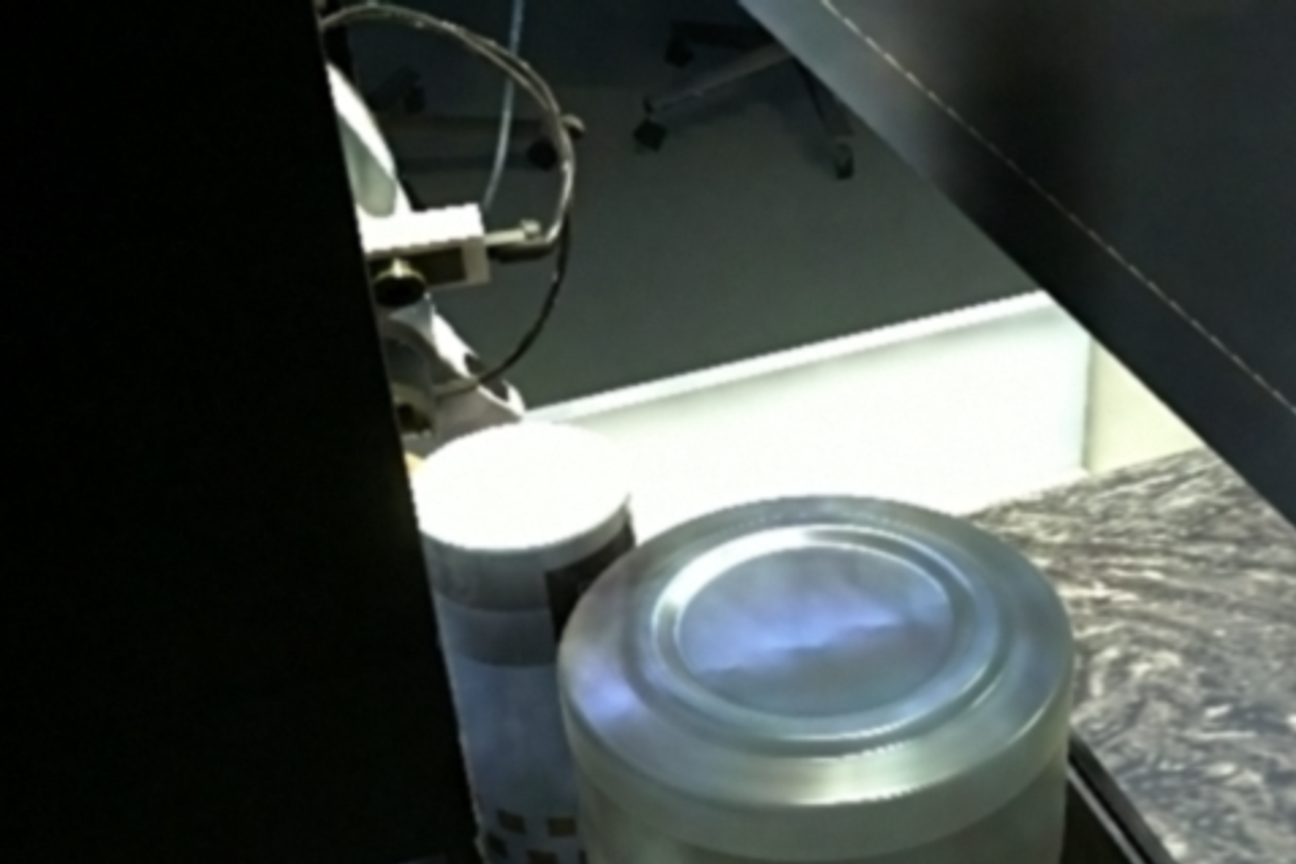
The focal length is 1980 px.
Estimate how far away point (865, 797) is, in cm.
56.9
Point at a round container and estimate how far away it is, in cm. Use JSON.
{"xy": [859, 732], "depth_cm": 58.2}
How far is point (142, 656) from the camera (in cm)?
24.1
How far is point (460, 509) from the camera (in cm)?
65.6
